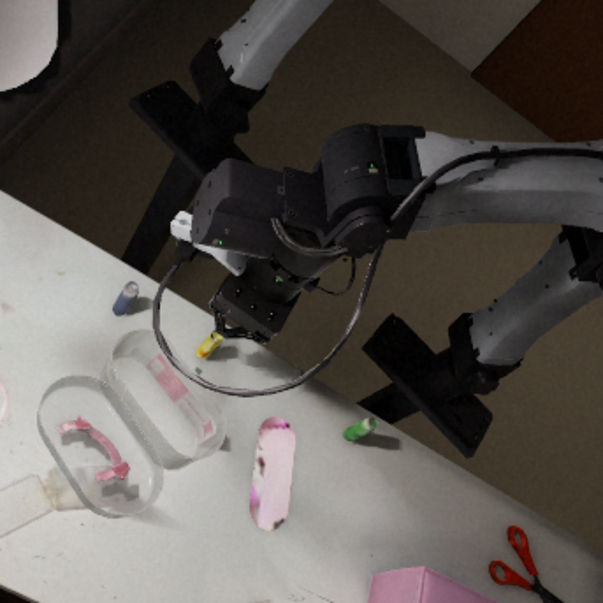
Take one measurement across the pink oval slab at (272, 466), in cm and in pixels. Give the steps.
Actual span ≈ 13.1 cm
Endpoints: (266, 530), (278, 416)
Apparent span = √((278 - 266)² + (530 - 416)²) = 115 px
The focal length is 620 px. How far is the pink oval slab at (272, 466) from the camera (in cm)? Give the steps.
Depth = focal length · actual span / apparent span = 620 · 13.1 / 115 = 70.6 cm
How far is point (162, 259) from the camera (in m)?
1.711
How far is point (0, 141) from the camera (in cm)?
152.4
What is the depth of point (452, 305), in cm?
218.4
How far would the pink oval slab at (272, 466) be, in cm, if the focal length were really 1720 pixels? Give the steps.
Depth = focal length · actual span / apparent span = 1720 · 13.1 / 115 = 195.9 cm
